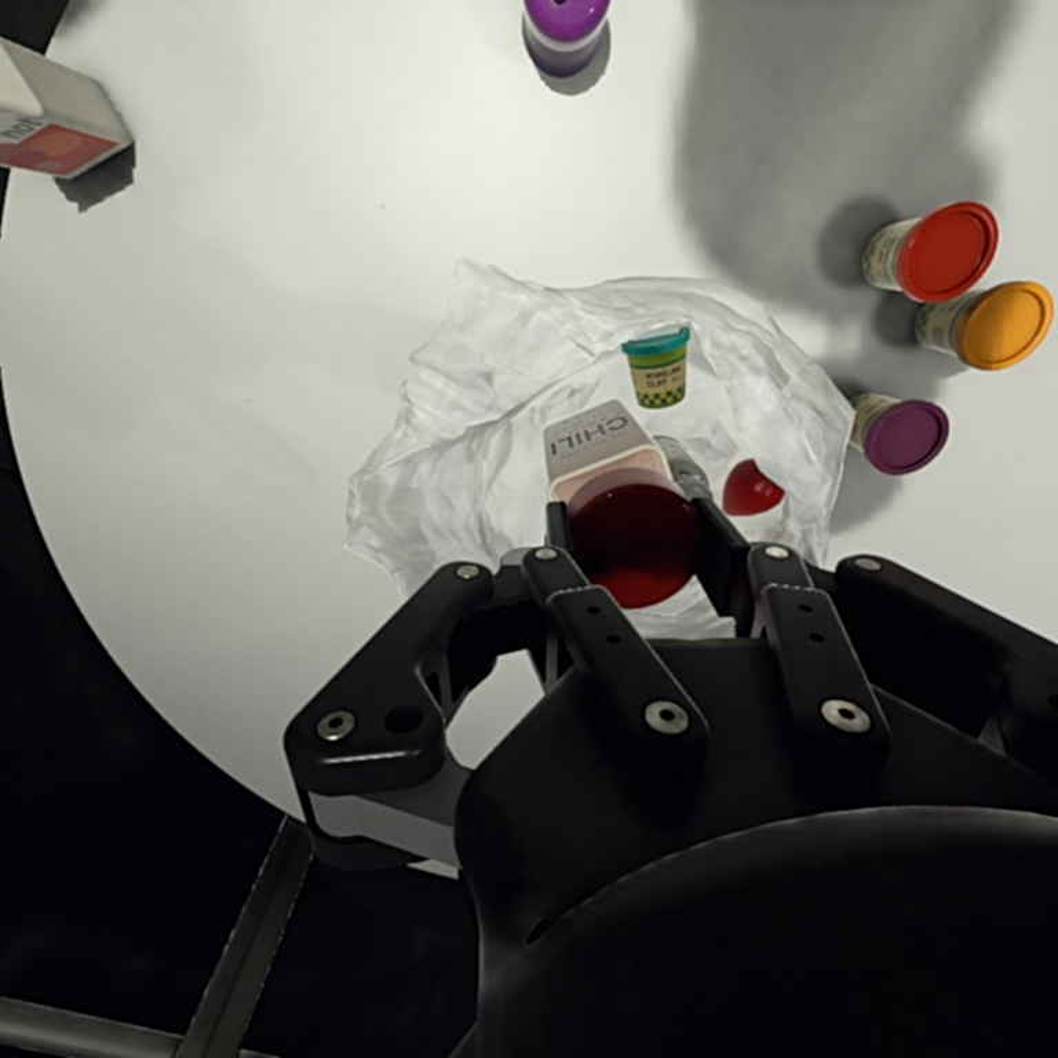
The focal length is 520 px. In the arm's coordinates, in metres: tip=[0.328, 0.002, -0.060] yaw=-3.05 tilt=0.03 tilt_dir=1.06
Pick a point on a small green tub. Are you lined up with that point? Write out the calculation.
Small green tub: at (664, 385)
Spot straight below the gripper: (619, 508)
Error right in the image ~ 0.056 m
Error up in the image ~ 0.006 m
Image right, in the arm's axes = (cos(yaw), sin(yaw)) = (cos(-3.05), sin(-3.05)) = (-0.996, -0.091)
Image up, in the arm's axes = (-sin(yaw), cos(yaw)) = (0.091, -0.996)
Move = error right * image right + error up * image up = 0.056 * (-0.996, -0.091) + 0.006 * (0.091, -0.996) = (-0.055, -0.011) m
New position = tip + move = (0.328, 0.002) + (-0.055, -0.011) = (0.273, -0.009) m
Distance to move = sqrt((-0.055)**2 + (-0.011)**2) = 0.056 m
Lined up (within 0.02 m)? 0.056 >= 0.02, so no
